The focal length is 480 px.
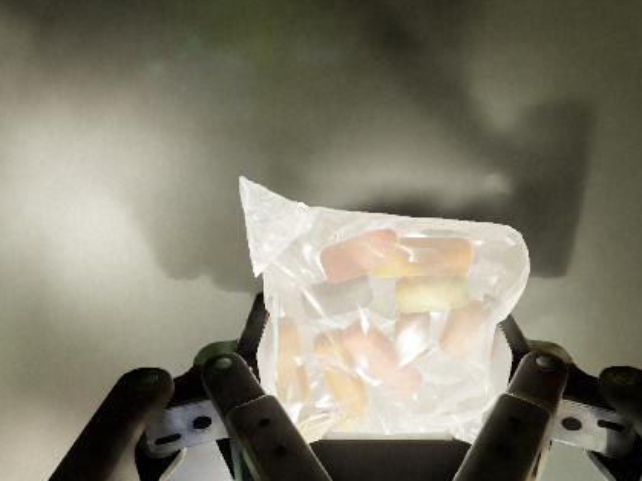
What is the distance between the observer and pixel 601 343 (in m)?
0.176

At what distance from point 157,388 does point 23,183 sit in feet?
0.291

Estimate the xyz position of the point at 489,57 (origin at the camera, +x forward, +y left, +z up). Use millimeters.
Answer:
(138, -49, 54)

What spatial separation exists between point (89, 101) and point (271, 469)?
0.396 ft

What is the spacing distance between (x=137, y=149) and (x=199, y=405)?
0.269ft

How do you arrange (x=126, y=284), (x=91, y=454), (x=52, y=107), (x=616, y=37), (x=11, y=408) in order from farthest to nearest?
(x=11, y=408) > (x=126, y=284) > (x=52, y=107) > (x=616, y=37) > (x=91, y=454)

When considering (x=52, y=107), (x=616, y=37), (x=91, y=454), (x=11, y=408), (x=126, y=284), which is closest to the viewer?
(x=91, y=454)

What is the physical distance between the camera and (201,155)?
15.7 centimetres

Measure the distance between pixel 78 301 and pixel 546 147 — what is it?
0.171 meters

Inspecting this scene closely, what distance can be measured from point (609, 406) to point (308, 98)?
0.119 m

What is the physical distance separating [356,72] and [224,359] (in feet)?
0.296

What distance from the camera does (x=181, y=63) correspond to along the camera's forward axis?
0.146 m

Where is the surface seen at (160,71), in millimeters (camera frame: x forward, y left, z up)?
(147, 47, 50)

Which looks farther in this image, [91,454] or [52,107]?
[52,107]

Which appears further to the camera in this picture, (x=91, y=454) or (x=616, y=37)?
(x=616, y=37)

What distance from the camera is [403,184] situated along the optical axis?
156 millimetres

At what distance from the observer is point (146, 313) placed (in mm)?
184

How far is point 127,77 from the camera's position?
149mm

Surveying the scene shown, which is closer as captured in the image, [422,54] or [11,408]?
[422,54]

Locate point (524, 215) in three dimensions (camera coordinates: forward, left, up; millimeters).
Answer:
(157, -69, 9)

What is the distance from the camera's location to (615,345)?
17.6 cm

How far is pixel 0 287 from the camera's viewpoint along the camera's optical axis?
183 mm

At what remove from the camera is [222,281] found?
0.577 feet
